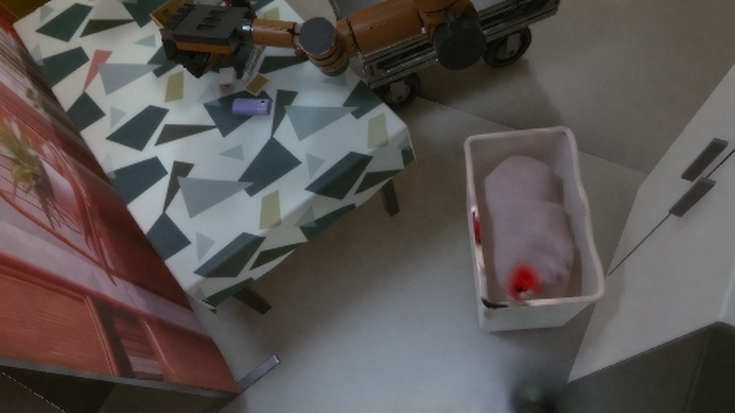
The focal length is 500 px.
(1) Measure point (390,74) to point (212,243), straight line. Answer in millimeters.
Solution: About 710 mm.
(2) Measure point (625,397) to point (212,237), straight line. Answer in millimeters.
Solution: About 857 mm.
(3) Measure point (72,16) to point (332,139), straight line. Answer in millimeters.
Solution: About 868 mm.
